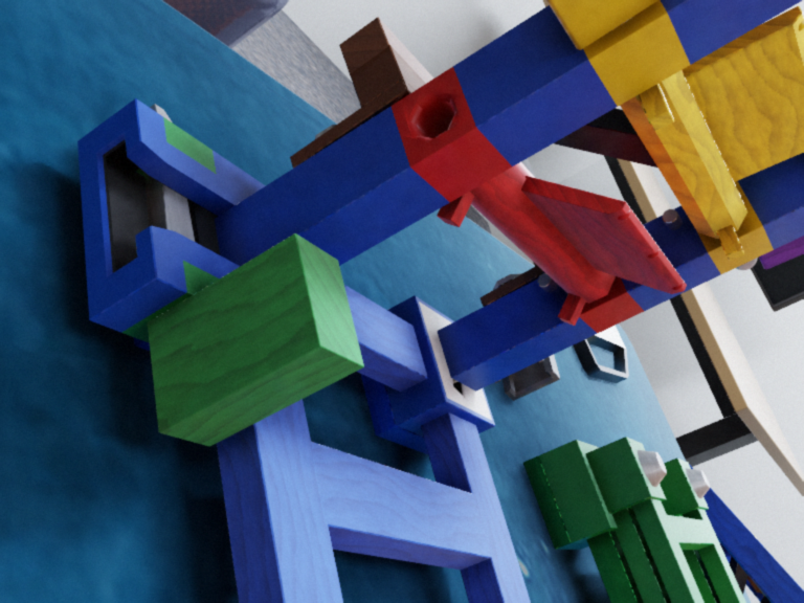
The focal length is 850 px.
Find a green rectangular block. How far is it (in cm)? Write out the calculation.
Pixel: (287, 328)
Edge pixels: (154, 390), (345, 292)
Apparent size = √((345 - 154)² + (390 - 292)²) = 215 px
Actual size ≈ 4.7 cm
Distance from the camera = focal length × actual size / apparent size = 850 × 4.7 / 215 = 18.6 cm
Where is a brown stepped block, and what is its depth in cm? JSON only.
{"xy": [401, 73], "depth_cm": 21.0}
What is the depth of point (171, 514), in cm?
19.8
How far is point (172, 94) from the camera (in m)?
0.291
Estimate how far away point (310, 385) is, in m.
0.180
